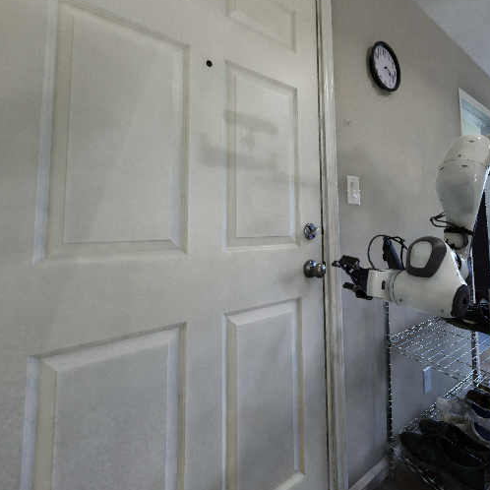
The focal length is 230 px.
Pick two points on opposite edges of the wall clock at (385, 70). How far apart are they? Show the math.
True span ≈ 24.2 cm
Opposite edges: (376, 42), (392, 91)
Span in the image = √((392 − 376)² + (91 − 42)²) = 52 px
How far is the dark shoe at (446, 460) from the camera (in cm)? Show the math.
True span ≈ 12.0 cm
Opposite edges: (438, 473), (456, 446)
Span in the image = √((456 − 438)² + (473 − 446)²) = 32 px
Depth = focal length × true span ÷ span in the image = 230 × 12.0 ÷ 32 = 86.2 cm
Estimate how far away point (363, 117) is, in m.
1.107
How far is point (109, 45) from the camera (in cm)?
57.5
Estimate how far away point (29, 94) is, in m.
0.490
